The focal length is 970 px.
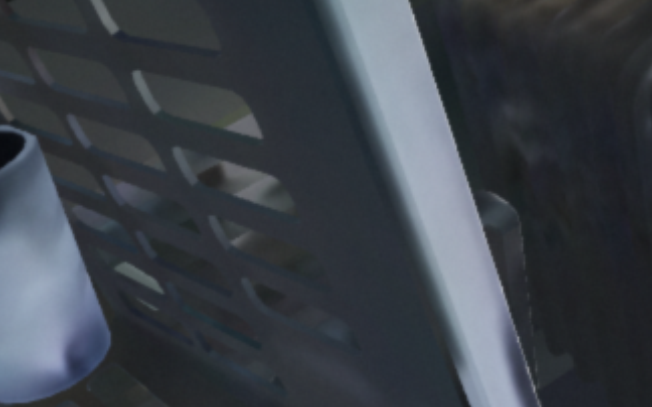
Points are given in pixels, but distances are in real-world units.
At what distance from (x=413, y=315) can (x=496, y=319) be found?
1.6cm

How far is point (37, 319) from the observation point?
0.858 ft

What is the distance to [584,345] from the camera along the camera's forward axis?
0.835 m

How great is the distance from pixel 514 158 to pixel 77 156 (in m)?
0.534

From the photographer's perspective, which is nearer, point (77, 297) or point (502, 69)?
point (77, 297)

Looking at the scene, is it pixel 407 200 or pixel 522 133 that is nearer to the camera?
pixel 407 200

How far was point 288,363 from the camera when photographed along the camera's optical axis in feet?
0.792

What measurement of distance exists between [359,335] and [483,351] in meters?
0.030

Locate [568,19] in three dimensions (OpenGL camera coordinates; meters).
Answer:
(0.144, 0.109, -0.591)

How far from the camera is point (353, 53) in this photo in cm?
14.2

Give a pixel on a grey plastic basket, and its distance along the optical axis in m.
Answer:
(314, 97), 0.153 m

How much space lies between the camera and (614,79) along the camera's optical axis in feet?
1.824

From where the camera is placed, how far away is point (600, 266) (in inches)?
28.12

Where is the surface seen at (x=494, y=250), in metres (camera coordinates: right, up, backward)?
(0.093, -0.026, -0.544)

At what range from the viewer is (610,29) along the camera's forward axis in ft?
1.832

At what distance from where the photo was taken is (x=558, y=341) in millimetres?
889

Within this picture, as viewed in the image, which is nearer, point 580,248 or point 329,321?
point 329,321

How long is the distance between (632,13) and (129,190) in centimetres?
31.9
